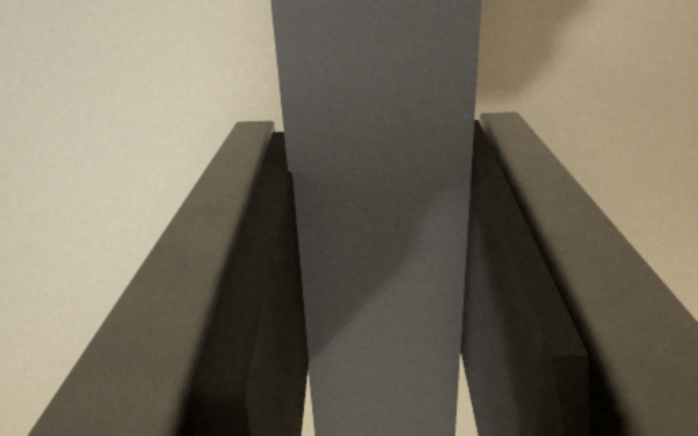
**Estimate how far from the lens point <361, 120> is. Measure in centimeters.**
6.0 centimeters.

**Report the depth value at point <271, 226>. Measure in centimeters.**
5.2 centimeters.

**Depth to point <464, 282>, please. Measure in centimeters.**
6.7 centimeters.

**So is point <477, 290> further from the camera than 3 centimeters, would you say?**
Yes.

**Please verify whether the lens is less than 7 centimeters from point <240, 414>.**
Yes.

